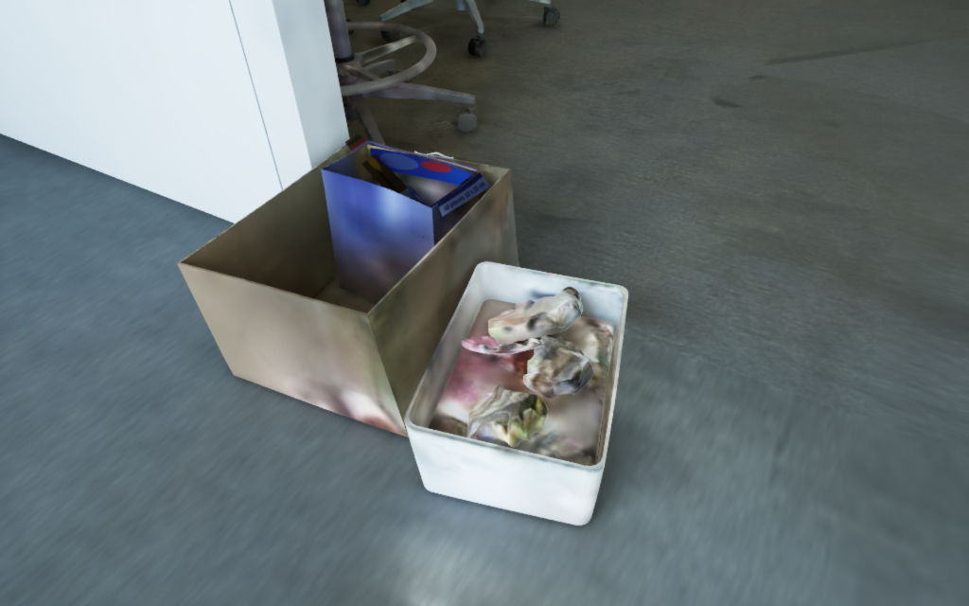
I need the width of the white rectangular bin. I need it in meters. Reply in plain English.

The width of the white rectangular bin is about 0.293 m.

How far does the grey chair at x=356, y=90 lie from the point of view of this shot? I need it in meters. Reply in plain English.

The grey chair at x=356, y=90 sits 1.526 m from the camera.

